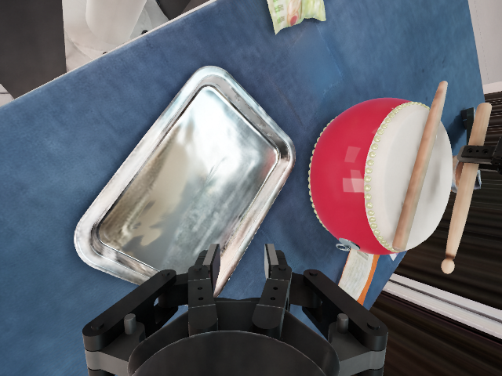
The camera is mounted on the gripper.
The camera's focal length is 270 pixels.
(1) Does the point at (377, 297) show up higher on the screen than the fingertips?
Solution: No
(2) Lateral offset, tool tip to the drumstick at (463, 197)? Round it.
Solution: Right: 27 centimeters
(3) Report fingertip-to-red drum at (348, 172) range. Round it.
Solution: 20 centimeters
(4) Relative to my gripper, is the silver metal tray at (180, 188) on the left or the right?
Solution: Left
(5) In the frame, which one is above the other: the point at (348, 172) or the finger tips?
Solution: The point at (348, 172)
